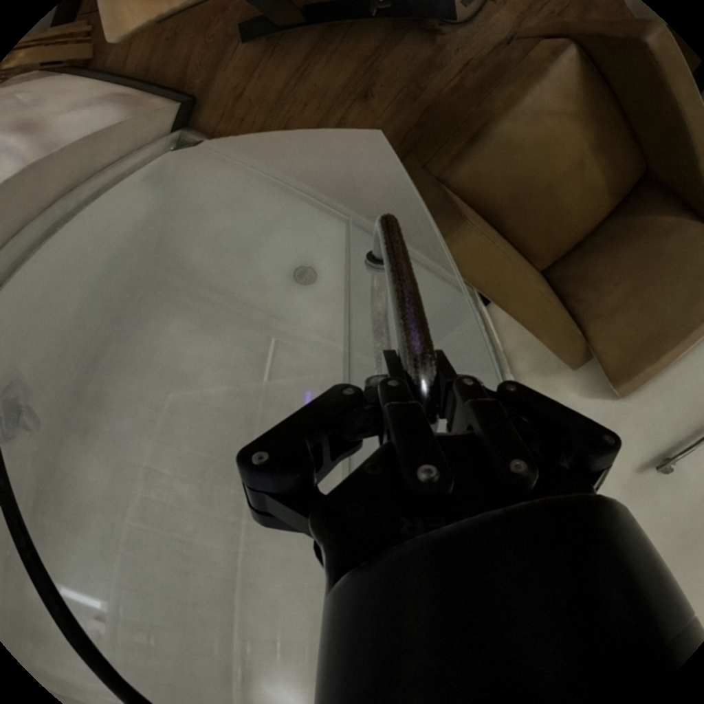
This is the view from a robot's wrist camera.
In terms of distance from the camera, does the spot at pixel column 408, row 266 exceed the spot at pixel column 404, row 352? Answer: Yes.
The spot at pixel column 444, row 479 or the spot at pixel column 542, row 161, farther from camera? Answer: spot at pixel column 542, row 161
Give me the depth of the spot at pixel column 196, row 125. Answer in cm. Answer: 87.7
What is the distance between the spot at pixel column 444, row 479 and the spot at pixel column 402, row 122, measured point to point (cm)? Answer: 122.4
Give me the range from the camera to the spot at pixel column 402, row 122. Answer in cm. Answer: 92.0
